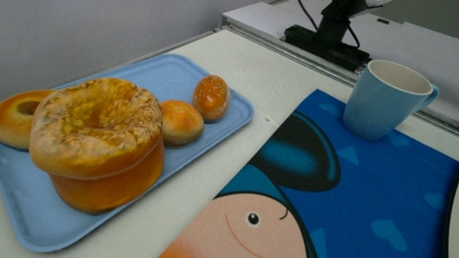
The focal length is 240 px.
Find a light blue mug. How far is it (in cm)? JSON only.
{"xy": [398, 90], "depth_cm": 30.2}
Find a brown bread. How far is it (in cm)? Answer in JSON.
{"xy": [112, 139], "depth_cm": 19.9}
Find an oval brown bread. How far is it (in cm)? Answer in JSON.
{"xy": [211, 109], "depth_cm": 33.3}
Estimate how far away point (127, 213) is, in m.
0.243
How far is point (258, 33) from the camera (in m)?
0.647
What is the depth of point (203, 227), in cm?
24.0
